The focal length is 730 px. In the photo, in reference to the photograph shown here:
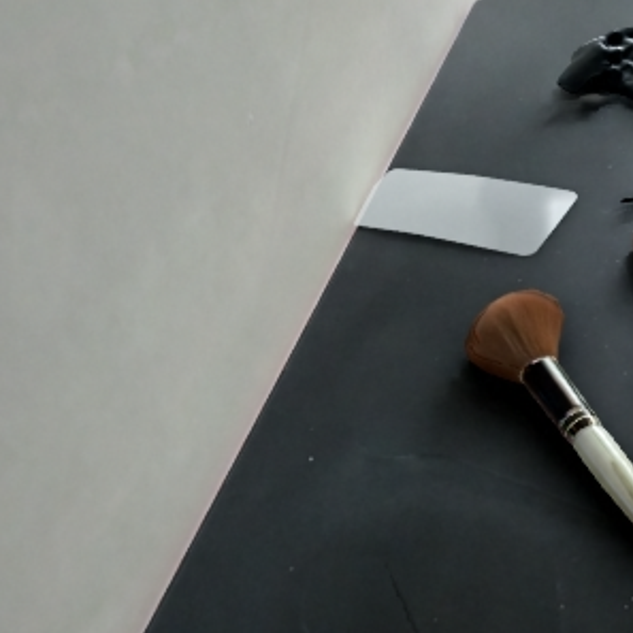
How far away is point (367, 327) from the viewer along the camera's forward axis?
0.469 m

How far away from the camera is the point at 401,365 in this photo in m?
0.432

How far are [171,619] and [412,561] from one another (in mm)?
123

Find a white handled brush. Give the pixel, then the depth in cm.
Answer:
[523, 352], 37.4 cm

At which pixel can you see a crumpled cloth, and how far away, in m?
(621, 60), 0.589 m

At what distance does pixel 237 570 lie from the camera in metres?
0.355

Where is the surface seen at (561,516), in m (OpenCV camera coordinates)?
(0.113, 0.093, 0.322)

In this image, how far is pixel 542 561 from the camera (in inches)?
12.10

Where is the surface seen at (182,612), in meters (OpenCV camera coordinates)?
(-0.067, 0.147, 0.346)

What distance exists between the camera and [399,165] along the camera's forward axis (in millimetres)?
612

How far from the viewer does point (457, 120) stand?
2.094 feet

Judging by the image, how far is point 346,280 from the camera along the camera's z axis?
515 mm

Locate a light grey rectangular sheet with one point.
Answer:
[495,224]

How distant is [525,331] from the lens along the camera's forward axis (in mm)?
377

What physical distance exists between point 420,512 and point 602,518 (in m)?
0.085
